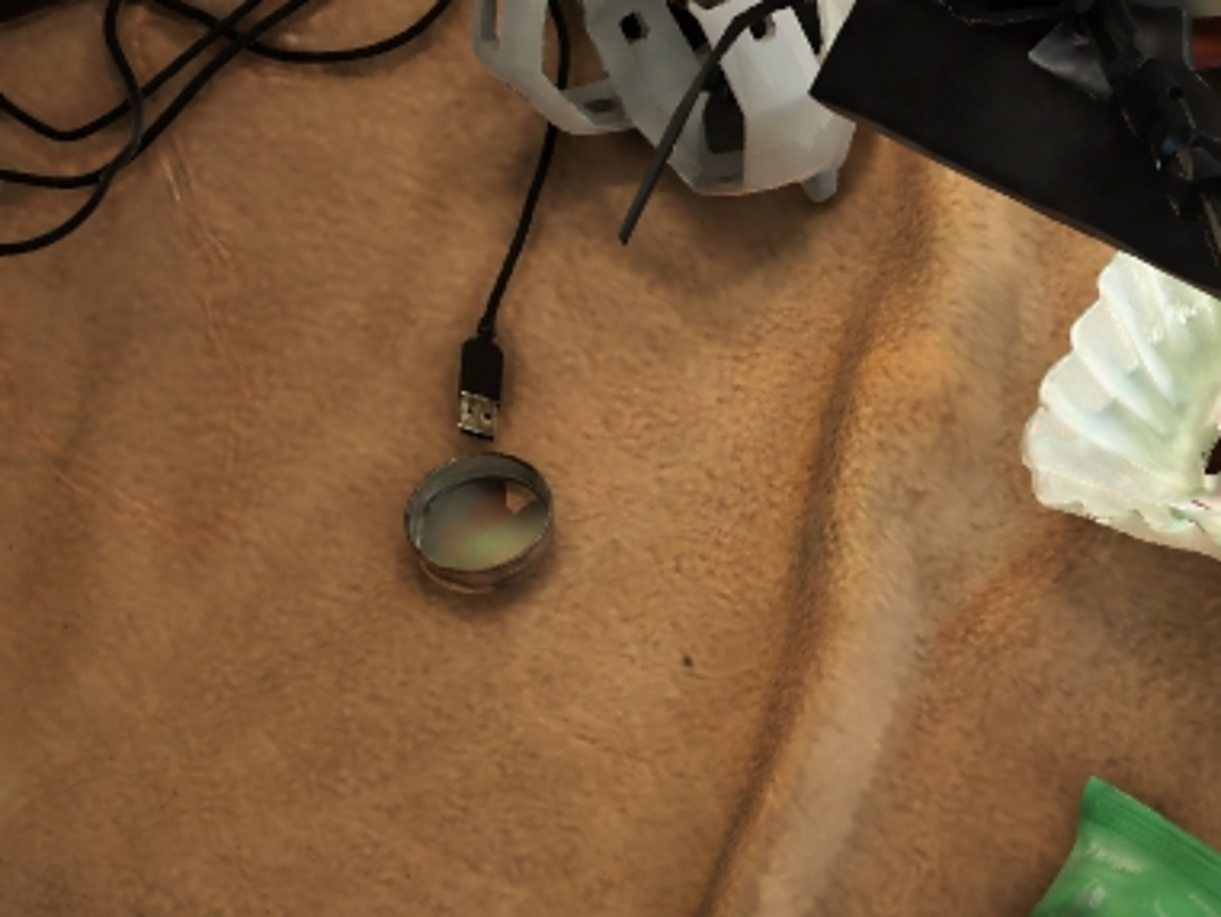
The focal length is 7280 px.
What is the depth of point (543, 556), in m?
2.177
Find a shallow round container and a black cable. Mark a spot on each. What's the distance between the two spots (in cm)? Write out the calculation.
Shallow round container: at (488, 533), depth: about 218.5 cm
Black cable: at (110, 168), depth: about 222.6 cm
Gap across the image: about 16.3 cm
Depth gap = 222.6 - 218.5 = 4.1 cm
Distance = sqrt(gap across the image^2 + depth gap^2) = sqrt(16.3^2 + 4.1^2) = 16.8 cm
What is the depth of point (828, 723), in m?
2.114
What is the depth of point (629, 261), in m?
2.238
